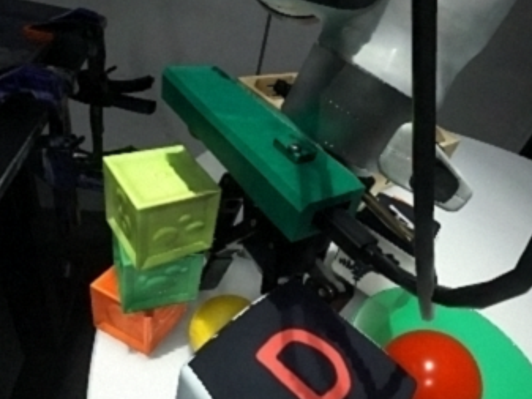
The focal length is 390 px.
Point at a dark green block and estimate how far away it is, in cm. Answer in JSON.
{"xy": [158, 279], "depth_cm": 27.4}
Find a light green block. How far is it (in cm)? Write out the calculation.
Position in the image: (157, 183)
Edge pixels: (156, 150), (172, 259)
Size in pixels = sqrt((172 - 156)**2 + (259 - 150)**2) = 110 px
Physical size ~ 7.3 cm
Depth = focal length * physical size / size in pixels = 390 * 7.3 / 110 = 25.9 cm
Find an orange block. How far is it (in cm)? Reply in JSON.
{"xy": [138, 336], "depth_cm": 31.1}
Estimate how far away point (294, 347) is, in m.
0.172
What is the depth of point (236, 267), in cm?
41.1
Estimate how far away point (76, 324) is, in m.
1.091
